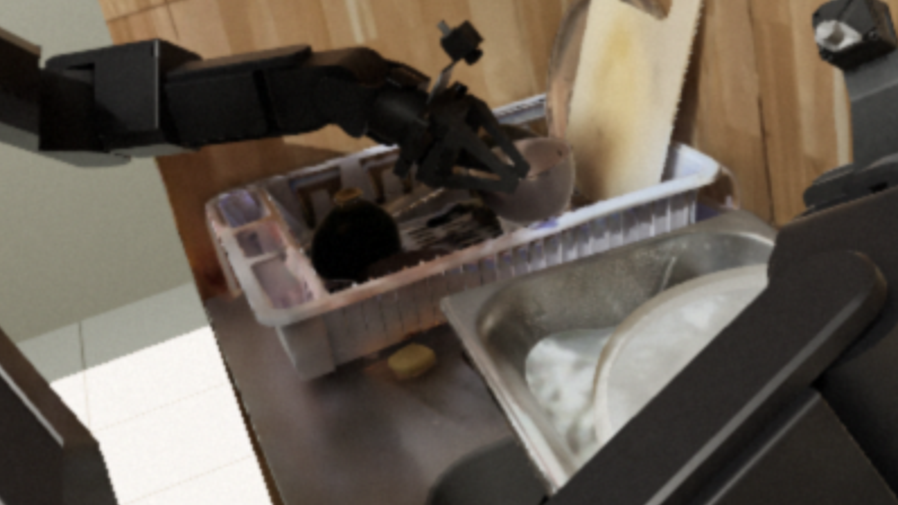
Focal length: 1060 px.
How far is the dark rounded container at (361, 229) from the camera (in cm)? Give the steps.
Physical size ≈ 10.0 cm
Edges: (328, 272), (380, 205)
Size in the image = sqrt((380 - 328)^2 + (272 - 205)^2) = 85 px
Depth = focal length * physical size / size in the image = 1060 * 10.0 / 85 = 124.7 cm
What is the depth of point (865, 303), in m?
0.337
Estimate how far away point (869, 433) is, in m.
0.347
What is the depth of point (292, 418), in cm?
103.2
